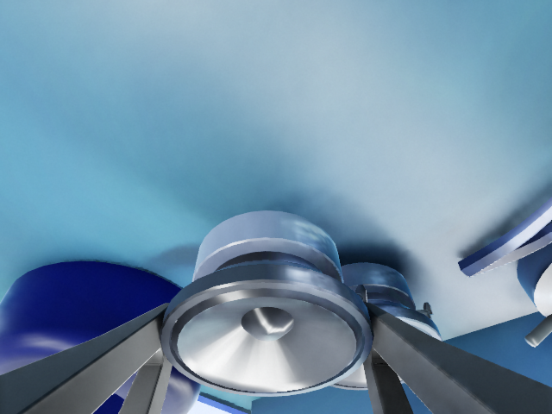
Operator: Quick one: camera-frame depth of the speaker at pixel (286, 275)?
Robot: roughly 0.083 m
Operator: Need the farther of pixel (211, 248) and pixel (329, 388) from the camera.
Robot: pixel (329, 388)
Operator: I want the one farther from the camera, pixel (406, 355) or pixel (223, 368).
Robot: pixel (223, 368)
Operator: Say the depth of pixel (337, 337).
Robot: roughly 0.101 m
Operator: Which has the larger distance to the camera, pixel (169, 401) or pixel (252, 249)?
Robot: pixel (169, 401)
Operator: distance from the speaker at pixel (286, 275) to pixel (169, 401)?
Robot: roughly 0.121 m
